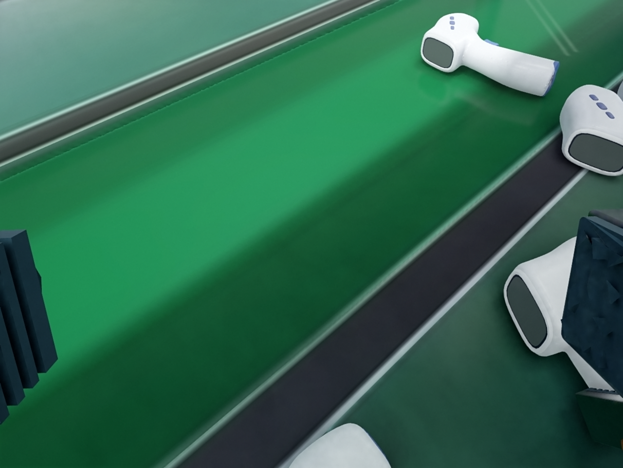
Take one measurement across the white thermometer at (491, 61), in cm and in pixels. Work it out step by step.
Actual size: about 13.9 cm
Opposite edges: (429, 30), (549, 90)
Size in the image = sqrt((549 - 429)^2 + (90 - 30)^2) = 134 px
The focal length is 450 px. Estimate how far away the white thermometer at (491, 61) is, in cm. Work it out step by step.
Depth = focal length * actual size / size in the image = 450 * 13.9 / 134 = 46.7 cm
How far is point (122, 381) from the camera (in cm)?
27.3
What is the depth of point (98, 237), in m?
0.351
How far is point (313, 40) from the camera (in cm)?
56.3
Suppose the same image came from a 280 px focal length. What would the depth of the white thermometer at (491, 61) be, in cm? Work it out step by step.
Depth = focal length * actual size / size in the image = 280 * 13.9 / 134 = 29.0 cm
